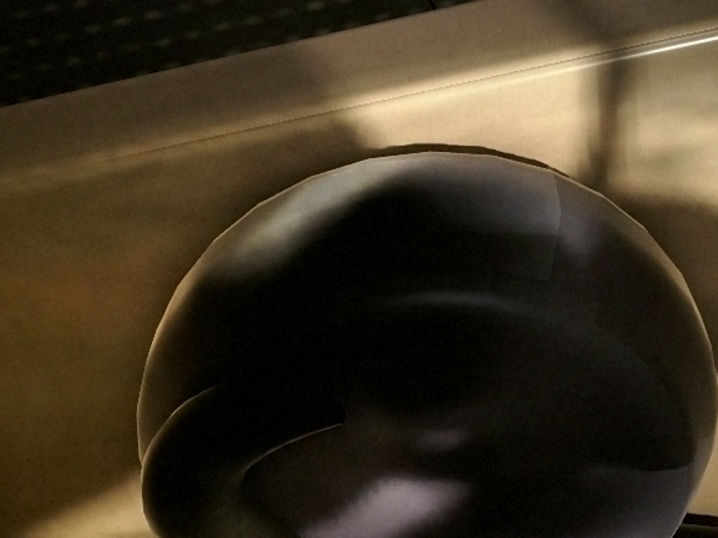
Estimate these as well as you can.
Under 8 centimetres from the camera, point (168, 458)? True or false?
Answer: false
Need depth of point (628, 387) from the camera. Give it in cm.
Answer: 14.1 centimetres
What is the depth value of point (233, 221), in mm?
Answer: 160 millimetres
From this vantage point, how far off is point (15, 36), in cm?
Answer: 95.4 centimetres
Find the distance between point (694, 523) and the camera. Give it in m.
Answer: 0.198 metres
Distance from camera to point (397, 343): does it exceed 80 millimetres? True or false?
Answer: true
